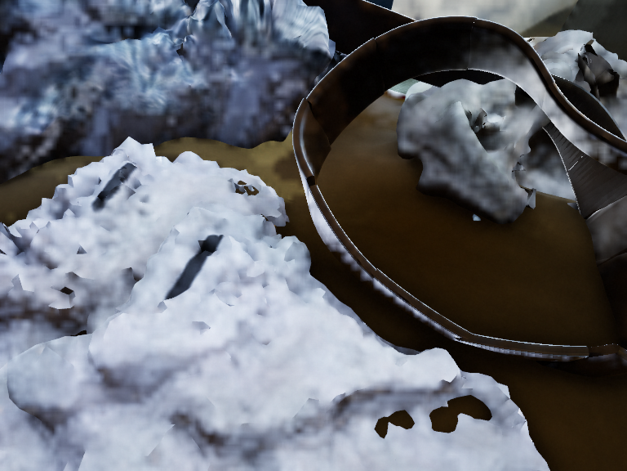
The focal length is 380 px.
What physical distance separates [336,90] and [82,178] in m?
0.111

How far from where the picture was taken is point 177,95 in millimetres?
208

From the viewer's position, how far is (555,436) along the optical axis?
0.380 feet

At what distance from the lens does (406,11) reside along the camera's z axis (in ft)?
7.423

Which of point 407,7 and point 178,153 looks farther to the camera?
point 407,7

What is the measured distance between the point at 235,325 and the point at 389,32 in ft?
0.398

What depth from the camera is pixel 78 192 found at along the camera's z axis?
159 mm

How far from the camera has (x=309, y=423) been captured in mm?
105

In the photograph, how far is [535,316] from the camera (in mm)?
150

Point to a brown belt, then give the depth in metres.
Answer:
(585,132), 0.130 metres

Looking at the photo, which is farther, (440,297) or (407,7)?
(407,7)

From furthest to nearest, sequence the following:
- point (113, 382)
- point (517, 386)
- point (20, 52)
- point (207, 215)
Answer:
point (20, 52)
point (207, 215)
point (517, 386)
point (113, 382)

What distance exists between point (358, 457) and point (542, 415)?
59 mm

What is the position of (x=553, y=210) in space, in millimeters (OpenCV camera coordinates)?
(123, -13, 197)

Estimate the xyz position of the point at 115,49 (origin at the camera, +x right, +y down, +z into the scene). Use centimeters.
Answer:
(-9.9, -9.3, 19.2)

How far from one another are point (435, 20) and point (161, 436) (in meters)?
0.164

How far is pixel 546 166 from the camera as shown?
25.9 centimetres

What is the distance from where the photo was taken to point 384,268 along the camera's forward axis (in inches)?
6.50
